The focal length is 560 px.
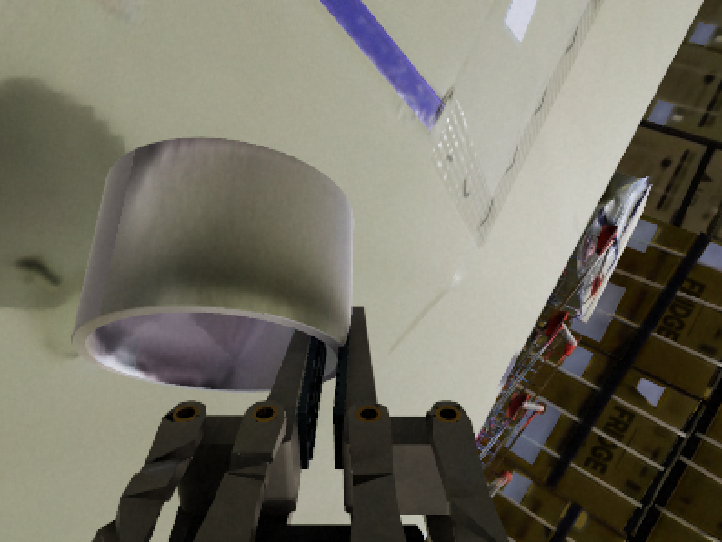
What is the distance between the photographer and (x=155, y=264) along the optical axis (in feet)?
0.478

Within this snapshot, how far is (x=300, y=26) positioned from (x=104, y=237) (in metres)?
0.189

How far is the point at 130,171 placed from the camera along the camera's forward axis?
16.5 cm

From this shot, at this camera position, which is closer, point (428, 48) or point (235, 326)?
point (235, 326)

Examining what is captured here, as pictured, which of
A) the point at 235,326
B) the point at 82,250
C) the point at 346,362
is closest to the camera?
the point at 346,362

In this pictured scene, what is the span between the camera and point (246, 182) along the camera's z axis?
15.8cm

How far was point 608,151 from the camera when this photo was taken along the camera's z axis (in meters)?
1.048

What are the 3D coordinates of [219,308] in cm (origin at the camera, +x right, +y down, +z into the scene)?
(-3.6, 0.9, 14.1)

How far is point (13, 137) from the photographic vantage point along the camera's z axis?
211 millimetres

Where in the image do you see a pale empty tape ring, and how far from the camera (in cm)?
(173, 244), 14.8 cm

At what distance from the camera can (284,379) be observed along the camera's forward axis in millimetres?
150

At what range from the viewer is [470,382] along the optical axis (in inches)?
38.30

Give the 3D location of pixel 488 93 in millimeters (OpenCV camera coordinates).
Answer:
(120, -166, 520)

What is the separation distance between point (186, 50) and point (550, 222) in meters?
0.784

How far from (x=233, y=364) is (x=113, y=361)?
43 mm

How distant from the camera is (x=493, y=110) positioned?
546 millimetres

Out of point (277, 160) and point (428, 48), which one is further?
point (428, 48)

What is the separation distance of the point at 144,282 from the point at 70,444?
206 millimetres
